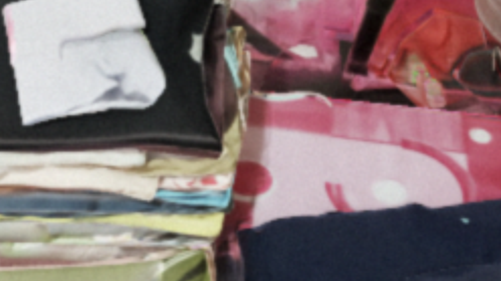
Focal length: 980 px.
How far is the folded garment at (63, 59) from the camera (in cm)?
111.8
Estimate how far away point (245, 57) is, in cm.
123.1
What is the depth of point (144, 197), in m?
1.115
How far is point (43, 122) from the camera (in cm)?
107.3
